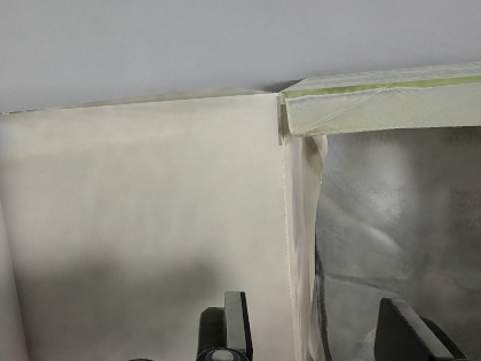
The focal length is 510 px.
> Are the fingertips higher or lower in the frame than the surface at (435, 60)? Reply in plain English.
The fingertips are lower in the frame.
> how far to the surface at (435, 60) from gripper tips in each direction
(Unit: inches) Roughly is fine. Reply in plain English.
Measured from the fingertips in the gripper frame, the surface at (435, 60) lies 4 inches to the right, 3 inches up and 7 inches forward.
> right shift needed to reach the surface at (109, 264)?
no
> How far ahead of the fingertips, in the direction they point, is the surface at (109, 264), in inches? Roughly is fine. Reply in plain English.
Moving straight along its axis, the tool tip reaches the level of the surface at (109, 264) after 3 inches.
